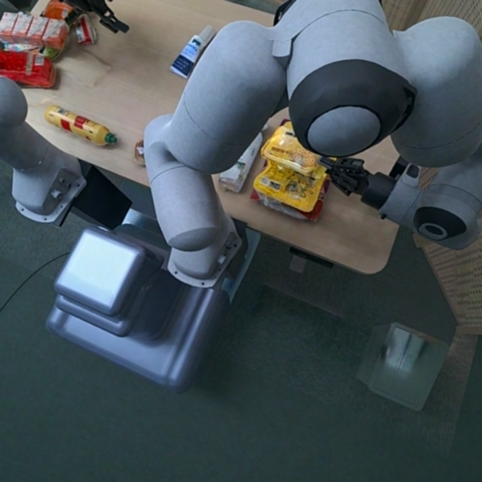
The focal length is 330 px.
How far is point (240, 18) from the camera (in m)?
1.10
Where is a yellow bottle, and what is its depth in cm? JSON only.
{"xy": [91, 133], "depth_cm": 96.4}
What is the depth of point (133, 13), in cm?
113.4
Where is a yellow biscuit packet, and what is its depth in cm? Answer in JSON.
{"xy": [283, 139], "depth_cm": 78.9}
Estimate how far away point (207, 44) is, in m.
1.08
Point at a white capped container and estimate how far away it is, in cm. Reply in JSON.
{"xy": [194, 47], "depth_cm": 104.5}
